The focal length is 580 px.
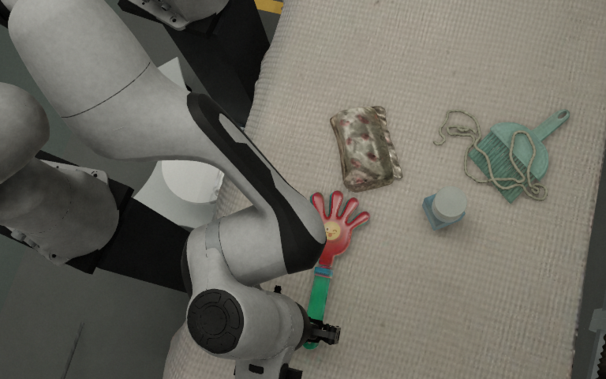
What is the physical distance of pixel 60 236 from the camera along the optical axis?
94.2 cm

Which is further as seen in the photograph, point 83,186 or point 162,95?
point 83,186

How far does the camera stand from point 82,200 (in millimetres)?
945

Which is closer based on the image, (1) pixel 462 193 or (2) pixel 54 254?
(1) pixel 462 193

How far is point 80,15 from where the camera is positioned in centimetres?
53.1

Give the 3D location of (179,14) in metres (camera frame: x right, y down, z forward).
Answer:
(-0.241, -0.341, 1.124)

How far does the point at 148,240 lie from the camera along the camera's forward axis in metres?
1.186

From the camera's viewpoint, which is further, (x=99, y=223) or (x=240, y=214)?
(x=99, y=223)

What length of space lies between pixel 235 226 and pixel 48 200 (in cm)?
33.8

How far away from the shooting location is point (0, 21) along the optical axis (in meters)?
0.589

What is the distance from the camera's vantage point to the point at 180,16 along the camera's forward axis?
44.34 inches

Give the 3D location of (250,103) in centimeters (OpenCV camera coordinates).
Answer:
(-13.3, -22.0, 146.3)

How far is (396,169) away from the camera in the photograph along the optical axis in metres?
1.012

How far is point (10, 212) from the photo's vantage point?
80.6cm

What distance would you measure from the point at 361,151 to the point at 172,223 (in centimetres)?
49.6

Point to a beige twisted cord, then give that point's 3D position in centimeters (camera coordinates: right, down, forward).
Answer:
(467, 174), at (28.5, -2.7, 99.6)

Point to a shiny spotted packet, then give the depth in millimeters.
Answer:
[359, 156], 995 millimeters

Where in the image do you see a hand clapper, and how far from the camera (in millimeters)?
[336,229], 987 millimeters

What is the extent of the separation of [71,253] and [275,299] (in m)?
0.461

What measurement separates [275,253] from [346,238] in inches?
12.83
